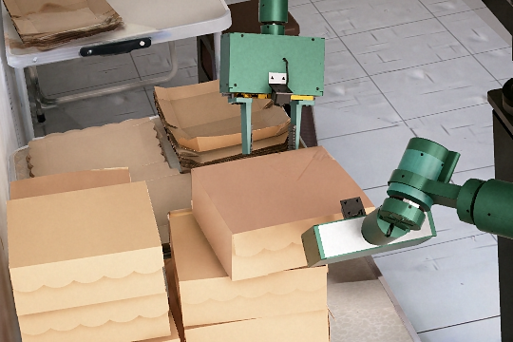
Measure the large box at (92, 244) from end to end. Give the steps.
True size ≈ 20.1 cm
Edge pixels: (8, 258), (158, 235)
Apparent size = √((158 − 8)² + (258 − 235)²) = 152 px
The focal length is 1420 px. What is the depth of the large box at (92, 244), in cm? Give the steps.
Depth = focal length × true size / apparent size = 1420 × 20.1 / 152 = 187.8 cm
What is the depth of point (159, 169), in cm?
285.8
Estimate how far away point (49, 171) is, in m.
2.918
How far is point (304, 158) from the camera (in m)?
2.064
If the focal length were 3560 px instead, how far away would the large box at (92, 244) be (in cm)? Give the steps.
Depth = focal length × true size / apparent size = 3560 × 20.1 / 152 = 470.8 cm
